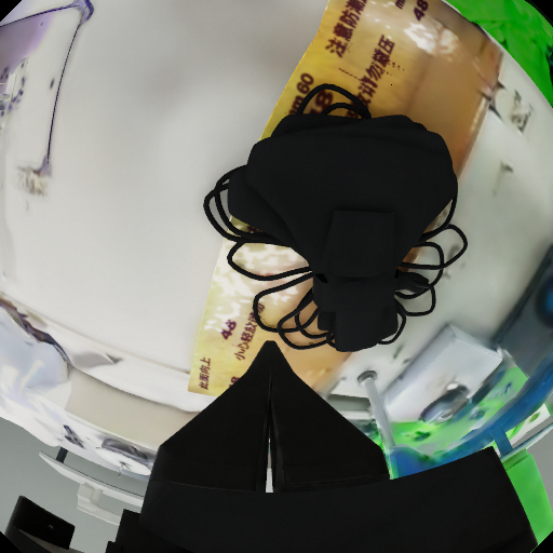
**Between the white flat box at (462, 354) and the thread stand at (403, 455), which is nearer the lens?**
thread stand

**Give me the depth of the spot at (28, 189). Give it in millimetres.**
192

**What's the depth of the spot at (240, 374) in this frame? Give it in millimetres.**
320

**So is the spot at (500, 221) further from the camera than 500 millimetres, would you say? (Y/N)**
N.

